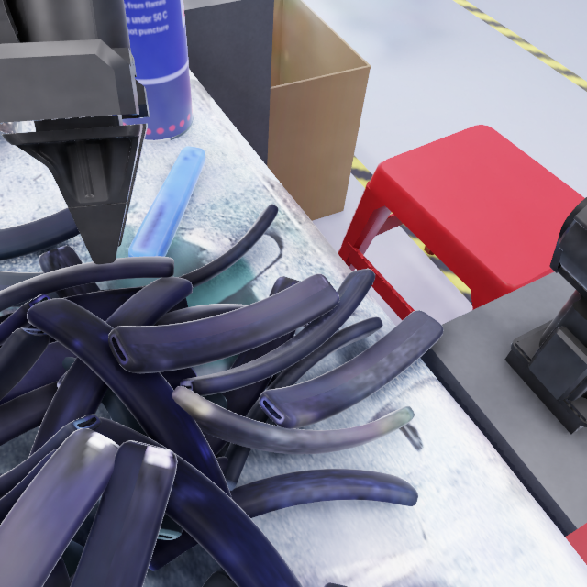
(1) Roughly how far is the blue bar @ 183,181 from the dark sleeve @ 160,264 in the actual scene? Answer in a sentence.
Solution: I'd say 13.1 centimetres.
(2) Please determine whether the spot at 229,502 is closer to the camera than the blue bar @ 183,181. True or false?
Solution: True.
(3) Can you estimate how far the spot at 46,519 is from the spot at 229,502? Tell me briefly.
Solution: Approximately 7.1 centimetres.
(4) Range to the spot at 194,348? Tell me briefly.
Solution: Somewhere near 28.7 centimetres.
